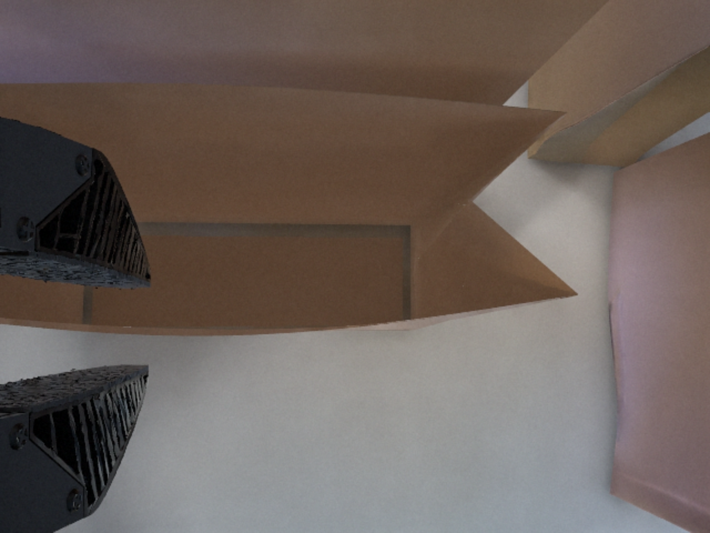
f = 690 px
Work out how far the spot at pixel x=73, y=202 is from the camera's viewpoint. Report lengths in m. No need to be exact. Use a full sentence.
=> The camera is separated from the spot at pixel x=73, y=202 by 0.15 m.
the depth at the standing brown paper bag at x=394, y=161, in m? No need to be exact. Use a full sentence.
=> From where the picture was taken, the standing brown paper bag at x=394, y=161 is about 0.27 m away.
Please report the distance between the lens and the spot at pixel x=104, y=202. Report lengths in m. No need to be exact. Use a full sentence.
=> Relative to the camera, the spot at pixel x=104, y=202 sits at a depth of 0.16 m.
